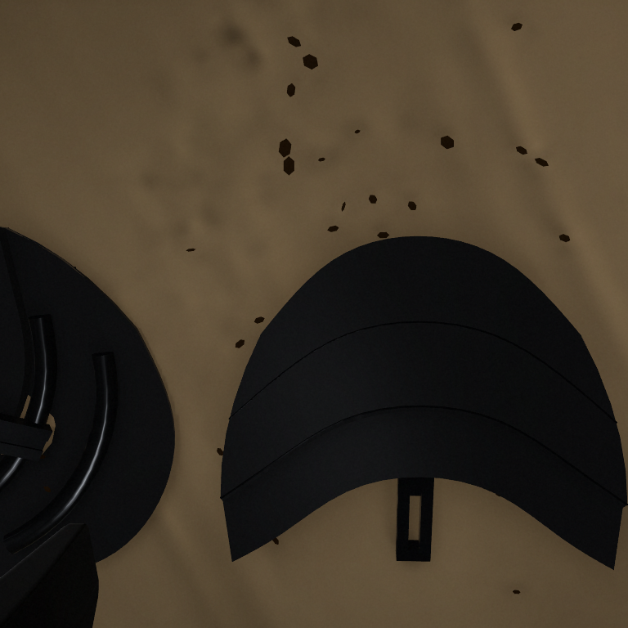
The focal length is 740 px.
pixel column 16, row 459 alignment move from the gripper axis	left: 2.9 inches / down: 0.6 inches
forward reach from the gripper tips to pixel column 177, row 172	2.6 inches
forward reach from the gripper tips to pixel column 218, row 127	2.7 inches
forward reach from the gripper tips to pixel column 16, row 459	1.6 inches
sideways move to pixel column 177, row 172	left: 1.5 inches
